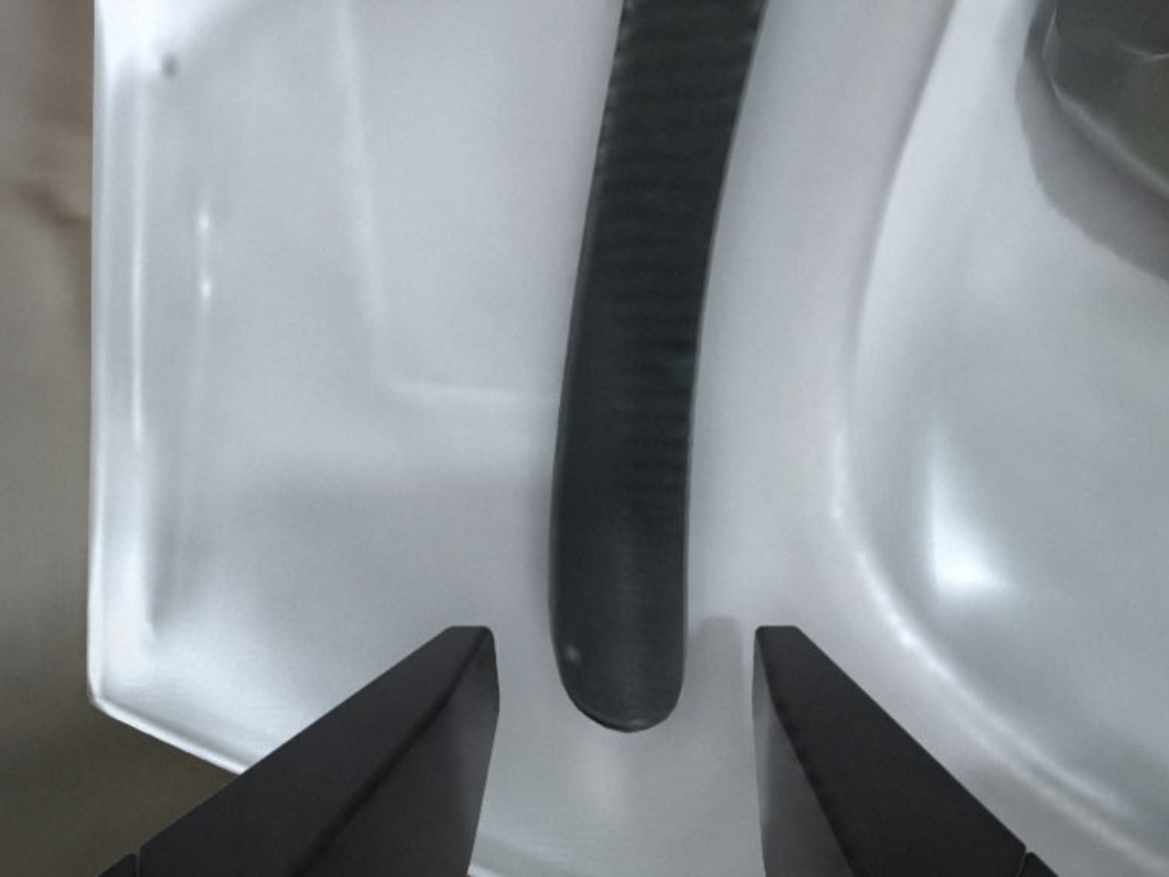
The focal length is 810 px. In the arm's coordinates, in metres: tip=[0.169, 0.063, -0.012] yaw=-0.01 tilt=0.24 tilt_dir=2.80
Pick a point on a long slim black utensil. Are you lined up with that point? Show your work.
Long slim black utensil: at (620, 456)
Going straight down, the gripper lands at: (657, 613)
Error right in the image ≈ -0.004 m
Error up in the image ≈ 0.019 m
Image right, in the arm's axes = (cos(yaw), sin(yaw)) = (cos(-0.01), sin(-0.01)) = (1.000, -0.010)
Image up, in the arm's axes = (-sin(yaw), cos(yaw)) = (0.010, 1.000)
Move = error right · image right + error up · image up = -0.004 · (1.000, -0.010) + 0.019 · (0.010, 1.000) = (-0.004, 0.019) m
New position = tip + move = (0.169, 0.063) + (-0.004, 0.019) = (0.165, 0.082) m
Distance to move = √((-0.004)² + 0.019²) = 0.019 m
Lined up (within 0.02 m)? 0.019 < 0.02, so yes
